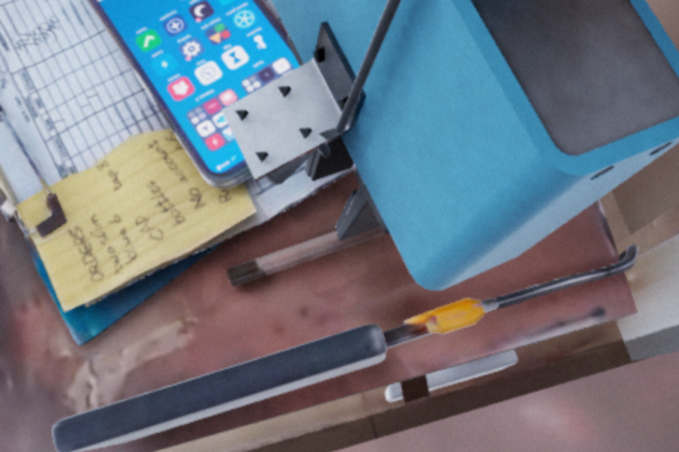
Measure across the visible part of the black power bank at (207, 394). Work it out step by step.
True size ≈ 13.2 cm
Opposite edges: (54, 443), (385, 339)
Size in pixels = √((385 − 54)² + (443 − 339)²) = 347 px
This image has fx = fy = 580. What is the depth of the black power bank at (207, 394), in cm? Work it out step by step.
Distance from the camera = focal length × true size / size in pixels = 580 × 13.2 / 347 = 22.1 cm
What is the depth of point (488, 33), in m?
0.118
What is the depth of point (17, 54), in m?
0.328
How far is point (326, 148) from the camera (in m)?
0.197
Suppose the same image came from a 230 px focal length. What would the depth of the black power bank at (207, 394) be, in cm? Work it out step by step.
Distance from the camera = focal length × true size / size in pixels = 230 × 13.2 / 347 = 8.7 cm
